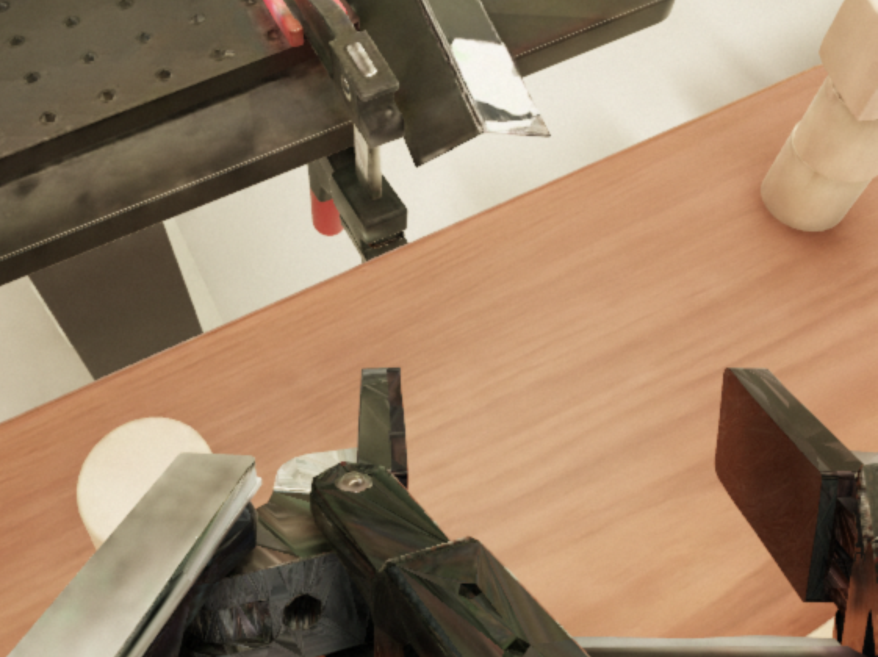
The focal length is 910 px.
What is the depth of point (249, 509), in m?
0.112
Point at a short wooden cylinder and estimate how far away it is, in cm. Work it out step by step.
Pixel: (827, 199)
Edge pixels: (774, 160), (845, 214)
Size in pixels = sqrt((845 - 774)**2 + (214 - 160)**2) = 89 px
Physical size ~ 2.9 cm
Distance = focal length * physical size / size in pixels = 910 * 2.9 / 89 = 29.7 cm
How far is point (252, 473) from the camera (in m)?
0.115
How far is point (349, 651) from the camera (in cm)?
11.9
